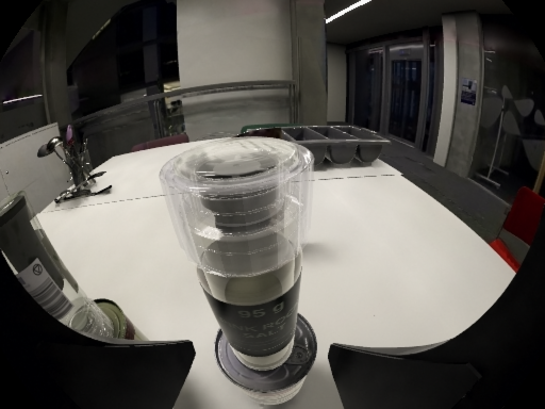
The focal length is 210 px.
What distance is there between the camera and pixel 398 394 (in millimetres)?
32

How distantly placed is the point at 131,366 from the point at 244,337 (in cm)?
4.9

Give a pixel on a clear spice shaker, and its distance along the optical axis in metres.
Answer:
(248,285), 0.062 metres

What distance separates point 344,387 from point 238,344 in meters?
0.05

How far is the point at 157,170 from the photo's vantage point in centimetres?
78.8

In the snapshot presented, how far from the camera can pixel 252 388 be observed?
0.335ft

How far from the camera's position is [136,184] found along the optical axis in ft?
2.21

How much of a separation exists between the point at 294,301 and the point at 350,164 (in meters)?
0.75

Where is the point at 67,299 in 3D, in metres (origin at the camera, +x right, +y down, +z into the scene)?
(-0.139, 0.065, 0.084)

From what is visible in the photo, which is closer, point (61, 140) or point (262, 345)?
point (262, 345)

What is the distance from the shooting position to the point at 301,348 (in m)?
0.13

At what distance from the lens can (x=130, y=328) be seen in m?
0.14

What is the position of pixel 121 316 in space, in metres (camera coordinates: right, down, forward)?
(-0.135, 0.101, 0.137)

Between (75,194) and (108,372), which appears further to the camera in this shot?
(75,194)

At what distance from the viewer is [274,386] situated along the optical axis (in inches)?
4.08

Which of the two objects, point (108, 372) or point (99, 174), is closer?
point (108, 372)

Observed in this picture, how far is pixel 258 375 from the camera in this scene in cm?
11.1

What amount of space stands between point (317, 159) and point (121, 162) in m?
1.06
